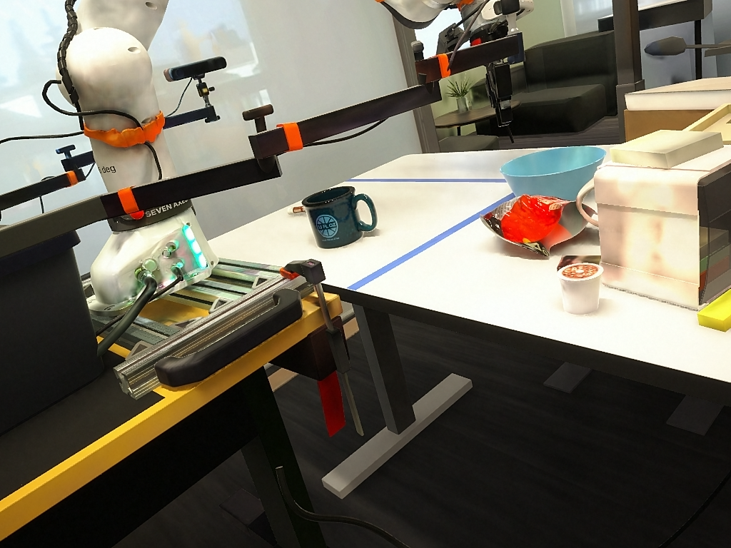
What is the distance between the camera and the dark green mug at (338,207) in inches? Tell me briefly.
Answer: 39.2 inches.
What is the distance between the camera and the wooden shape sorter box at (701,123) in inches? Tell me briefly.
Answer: 26.2 inches.
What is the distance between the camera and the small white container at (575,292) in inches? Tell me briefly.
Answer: 23.2 inches.
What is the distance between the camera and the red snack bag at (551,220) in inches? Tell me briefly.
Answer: 28.7 inches.
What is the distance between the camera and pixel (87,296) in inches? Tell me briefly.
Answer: 40.7 inches.
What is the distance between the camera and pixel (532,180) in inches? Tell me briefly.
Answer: 35.7 inches.
